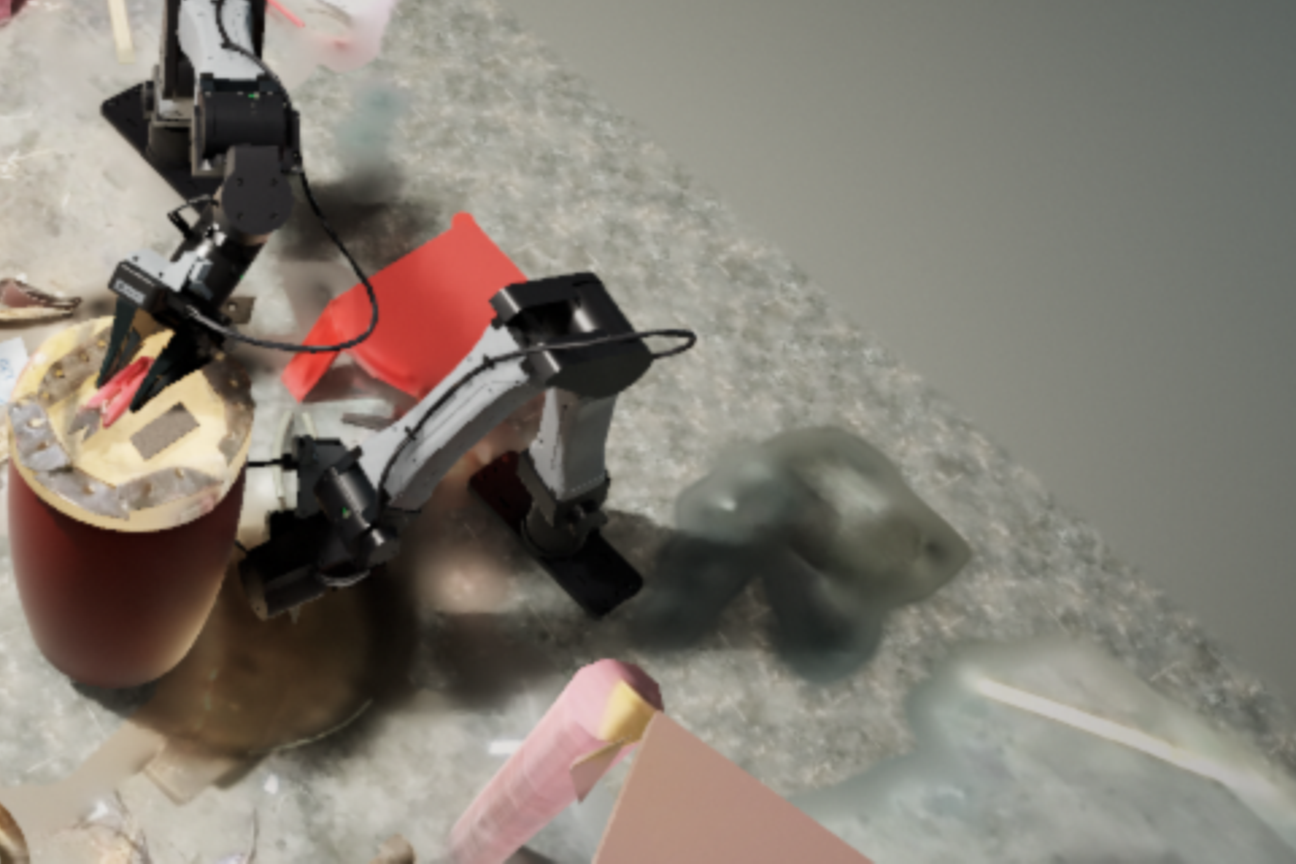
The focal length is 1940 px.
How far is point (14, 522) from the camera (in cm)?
161.8
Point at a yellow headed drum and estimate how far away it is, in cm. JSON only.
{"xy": [166, 538], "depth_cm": 155.7}
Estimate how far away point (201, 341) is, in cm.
153.9
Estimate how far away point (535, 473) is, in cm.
183.9
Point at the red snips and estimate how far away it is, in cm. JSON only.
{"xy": [109, 395], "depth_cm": 155.1}
